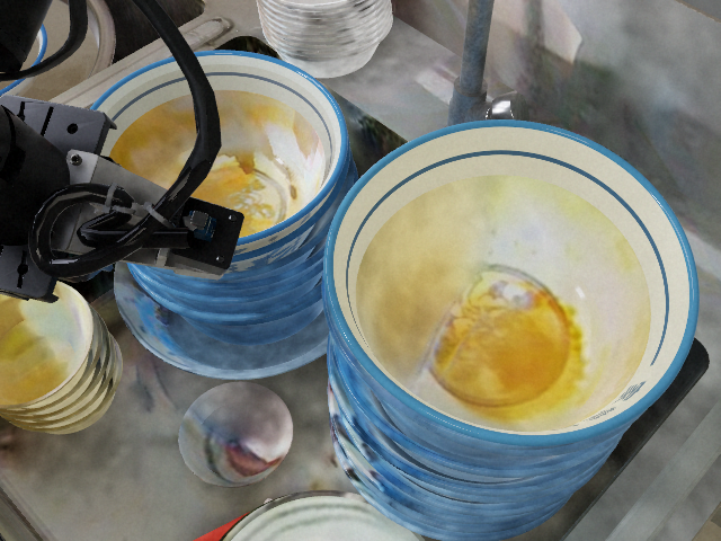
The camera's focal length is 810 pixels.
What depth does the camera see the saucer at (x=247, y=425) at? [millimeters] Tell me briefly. About 730 millimeters.
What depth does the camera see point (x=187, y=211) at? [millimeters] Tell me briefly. About 391 millimeters.
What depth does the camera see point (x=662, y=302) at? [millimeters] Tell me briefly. About 448 millimeters.
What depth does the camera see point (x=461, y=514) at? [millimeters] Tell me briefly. About 531 millimeters.
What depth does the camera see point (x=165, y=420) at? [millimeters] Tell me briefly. About 734 millimeters.
